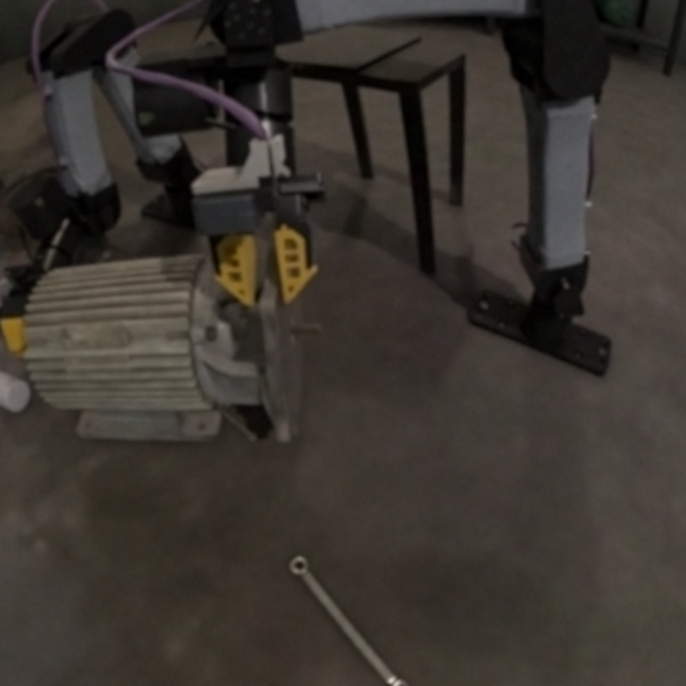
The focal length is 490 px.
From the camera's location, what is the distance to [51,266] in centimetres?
53.3

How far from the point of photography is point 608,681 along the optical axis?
13.06 inches

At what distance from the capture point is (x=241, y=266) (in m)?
0.367

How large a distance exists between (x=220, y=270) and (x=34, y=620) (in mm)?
405

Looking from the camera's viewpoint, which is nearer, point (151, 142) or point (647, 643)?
point (647, 643)

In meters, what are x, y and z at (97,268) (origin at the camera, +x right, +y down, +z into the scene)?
(-0.256, -0.081, 0.461)

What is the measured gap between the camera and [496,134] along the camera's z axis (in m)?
1.048

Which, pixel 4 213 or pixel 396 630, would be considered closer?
pixel 396 630

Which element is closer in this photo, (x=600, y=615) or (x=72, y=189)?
(x=600, y=615)

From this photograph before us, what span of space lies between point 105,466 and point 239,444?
16.0 cm

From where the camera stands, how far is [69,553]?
1.386 feet

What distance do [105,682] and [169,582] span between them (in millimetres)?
123

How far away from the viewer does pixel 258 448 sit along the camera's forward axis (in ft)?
1.686

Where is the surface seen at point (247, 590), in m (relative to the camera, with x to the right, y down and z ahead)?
(-0.088, 0.233, 0.409)

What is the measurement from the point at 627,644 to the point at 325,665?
29.7 centimetres

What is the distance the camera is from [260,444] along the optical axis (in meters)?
0.517

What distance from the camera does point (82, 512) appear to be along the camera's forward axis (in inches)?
17.91
